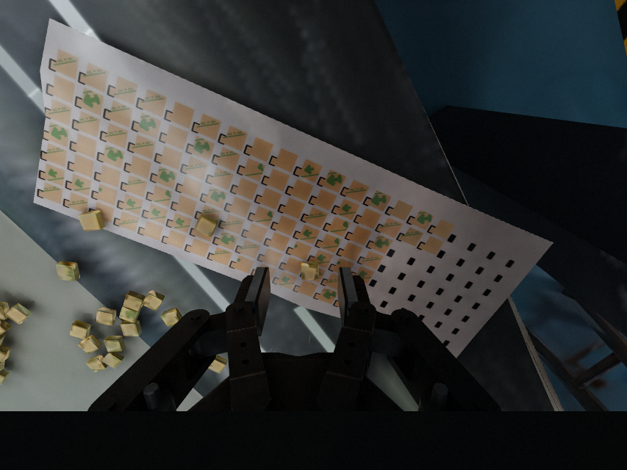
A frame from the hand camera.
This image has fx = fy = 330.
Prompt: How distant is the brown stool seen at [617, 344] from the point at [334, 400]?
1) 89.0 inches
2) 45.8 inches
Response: 2)

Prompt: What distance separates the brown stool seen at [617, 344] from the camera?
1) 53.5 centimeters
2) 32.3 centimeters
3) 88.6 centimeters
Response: 3)

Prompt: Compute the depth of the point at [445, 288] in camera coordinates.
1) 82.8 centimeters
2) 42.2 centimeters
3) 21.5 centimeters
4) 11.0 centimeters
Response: 3)

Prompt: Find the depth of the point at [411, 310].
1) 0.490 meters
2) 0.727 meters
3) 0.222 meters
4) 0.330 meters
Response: 3)

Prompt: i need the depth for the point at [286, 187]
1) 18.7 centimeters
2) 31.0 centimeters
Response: 1)

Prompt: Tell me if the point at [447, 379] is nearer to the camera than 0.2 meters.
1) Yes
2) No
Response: 1)

